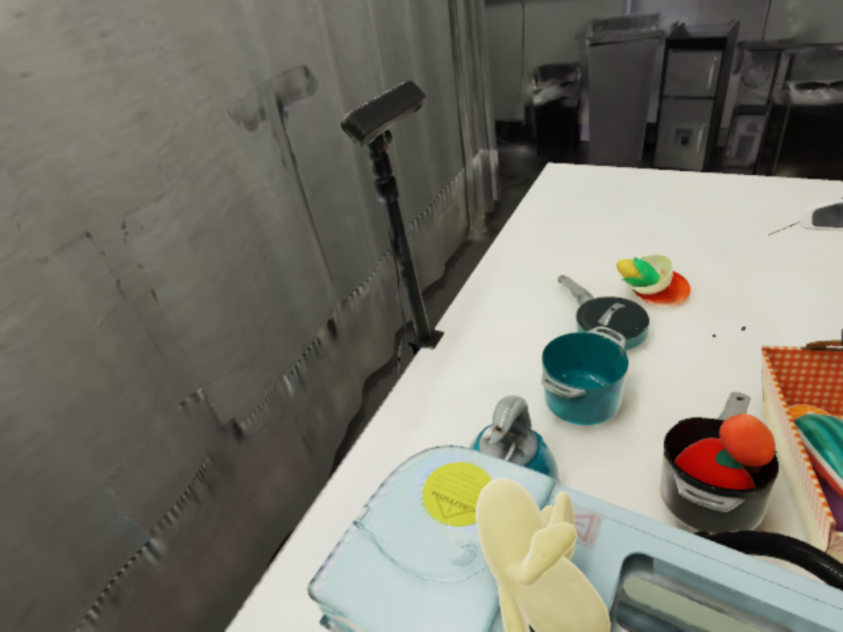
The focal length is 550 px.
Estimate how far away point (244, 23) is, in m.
1.100
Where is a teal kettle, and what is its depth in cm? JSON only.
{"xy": [545, 457], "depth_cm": 66.3}
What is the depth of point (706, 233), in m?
1.096
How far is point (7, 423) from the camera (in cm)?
78.8
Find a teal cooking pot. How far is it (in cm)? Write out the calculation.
Pixel: (586, 369)
Opposite edges: (584, 331), (584, 425)
Span in the image = 425 − 331 = 94 px
Physical span ≈ 13.5 cm
Depth = focal length × physical span ÷ span in the image = 550 × 13.5 ÷ 94 = 79.0 cm
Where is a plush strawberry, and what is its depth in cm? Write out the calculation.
Pixel: (750, 429)
Opposite edges: (731, 456), (763, 424)
Span in the image = √((763 − 731)² + (456 − 424)²) = 45 px
Physical span ≈ 4.9 cm
Depth = focal length × physical span ÷ span in the image = 550 × 4.9 ÷ 45 = 59.9 cm
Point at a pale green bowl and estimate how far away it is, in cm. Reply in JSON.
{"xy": [663, 263], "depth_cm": 96.5}
